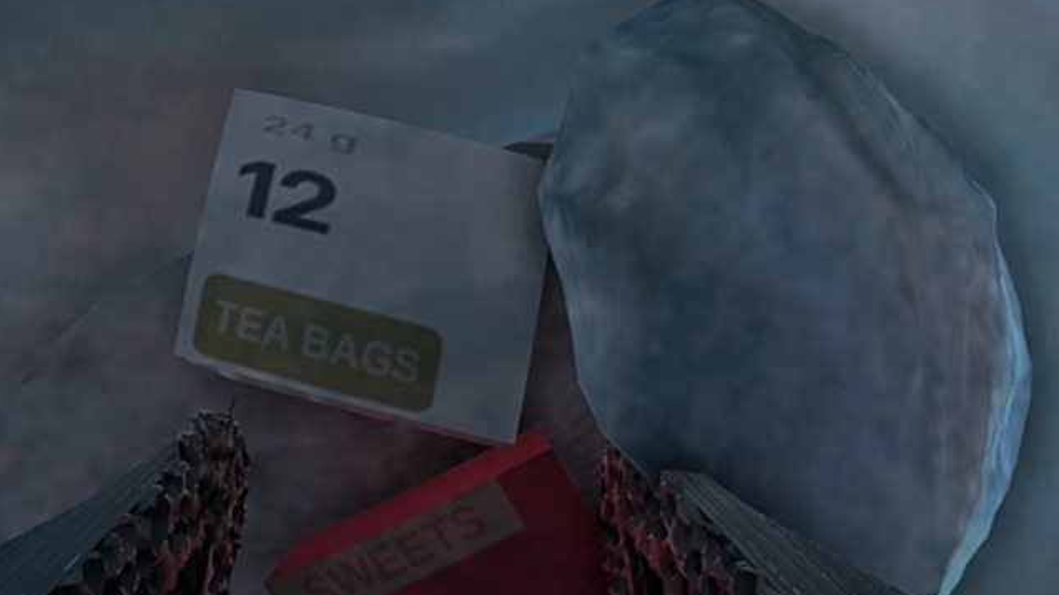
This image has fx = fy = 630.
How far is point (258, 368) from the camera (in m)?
0.089
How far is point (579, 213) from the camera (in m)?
0.081
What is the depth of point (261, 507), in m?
0.124
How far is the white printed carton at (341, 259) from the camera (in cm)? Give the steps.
True size ~ 5.4 cm
Endpoints: (199, 225), (538, 306)
Apparent size = sqrt((538 - 199)**2 + (306 - 225)**2) = 349 px
Depth = focal length * true size / apparent size = 630 * 5.4 / 349 = 9.7 cm
